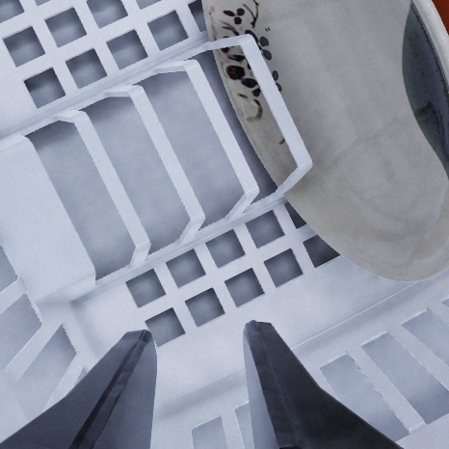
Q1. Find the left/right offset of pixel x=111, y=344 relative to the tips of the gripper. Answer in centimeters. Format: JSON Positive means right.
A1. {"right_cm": -4.4}

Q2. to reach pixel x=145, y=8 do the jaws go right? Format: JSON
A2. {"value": false}

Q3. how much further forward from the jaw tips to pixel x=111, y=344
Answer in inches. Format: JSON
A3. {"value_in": 3.7}

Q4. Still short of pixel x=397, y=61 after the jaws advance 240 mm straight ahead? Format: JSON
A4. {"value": false}

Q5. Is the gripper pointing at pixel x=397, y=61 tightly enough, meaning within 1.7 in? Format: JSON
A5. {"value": false}

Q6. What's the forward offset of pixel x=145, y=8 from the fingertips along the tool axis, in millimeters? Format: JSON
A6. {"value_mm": 197}

